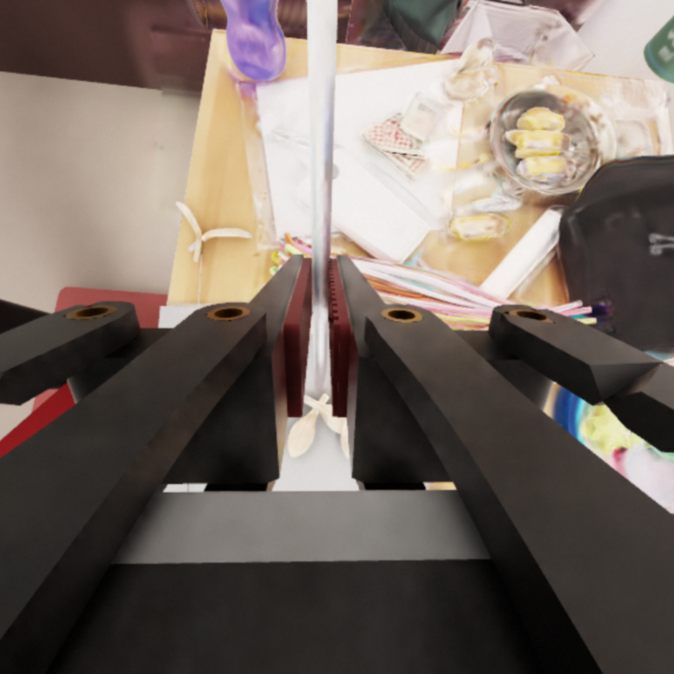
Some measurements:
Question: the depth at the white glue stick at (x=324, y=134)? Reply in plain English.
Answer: Its depth is about 8.6cm.

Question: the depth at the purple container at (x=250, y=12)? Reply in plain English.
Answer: Its depth is about 32.3cm.

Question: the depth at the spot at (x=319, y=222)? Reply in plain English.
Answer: Its depth is about 10.3cm.

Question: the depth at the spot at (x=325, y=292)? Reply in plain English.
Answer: Its depth is about 12.3cm.

